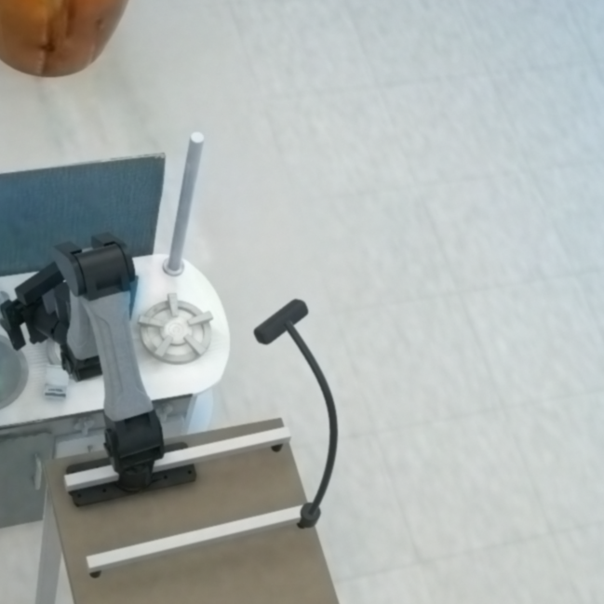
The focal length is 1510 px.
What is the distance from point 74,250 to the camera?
89.37 inches

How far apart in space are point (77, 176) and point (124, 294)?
380mm

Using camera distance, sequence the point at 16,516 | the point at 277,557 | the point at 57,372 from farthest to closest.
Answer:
1. the point at 16,516
2. the point at 57,372
3. the point at 277,557

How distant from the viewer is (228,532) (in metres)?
2.35

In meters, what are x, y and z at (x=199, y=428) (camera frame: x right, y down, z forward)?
(-0.197, 0.244, 2.927)

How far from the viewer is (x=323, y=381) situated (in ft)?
7.01

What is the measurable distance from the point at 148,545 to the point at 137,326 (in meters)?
0.55

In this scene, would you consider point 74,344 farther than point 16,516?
No

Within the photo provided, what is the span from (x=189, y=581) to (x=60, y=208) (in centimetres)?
70.3

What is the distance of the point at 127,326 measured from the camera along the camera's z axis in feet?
7.48

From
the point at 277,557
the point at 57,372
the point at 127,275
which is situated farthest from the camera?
the point at 57,372

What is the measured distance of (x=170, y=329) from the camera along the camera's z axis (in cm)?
274.4

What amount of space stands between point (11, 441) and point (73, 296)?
0.41 m

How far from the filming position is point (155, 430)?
2324mm

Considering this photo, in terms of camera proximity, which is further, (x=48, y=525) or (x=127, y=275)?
(x=48, y=525)

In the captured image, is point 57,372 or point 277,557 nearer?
point 277,557

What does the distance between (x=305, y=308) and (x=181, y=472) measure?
419 mm

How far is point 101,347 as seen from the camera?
228.5 centimetres

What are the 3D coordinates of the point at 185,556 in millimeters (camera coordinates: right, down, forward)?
(-182, 398, 2378)

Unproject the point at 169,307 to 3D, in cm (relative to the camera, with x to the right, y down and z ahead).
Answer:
(-24.0, 1.0, 276.0)

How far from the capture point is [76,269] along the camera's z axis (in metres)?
2.23

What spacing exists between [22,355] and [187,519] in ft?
1.57

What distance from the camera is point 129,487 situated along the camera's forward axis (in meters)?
2.40
